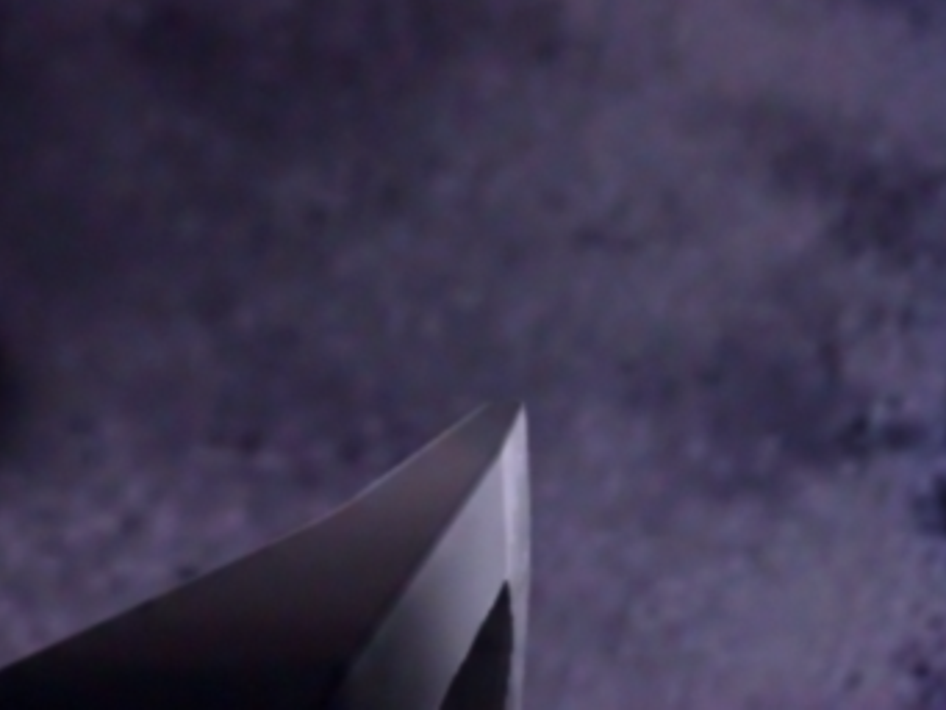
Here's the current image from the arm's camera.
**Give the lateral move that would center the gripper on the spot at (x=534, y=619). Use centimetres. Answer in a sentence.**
Measured sideways from the fingers, the position of the spot at (x=534, y=619) is 2 cm left.

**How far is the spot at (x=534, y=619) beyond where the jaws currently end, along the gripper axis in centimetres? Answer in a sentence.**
Moving straight along its axis, the tool tip reaches the level of the spot at (x=534, y=619) after 6 cm.

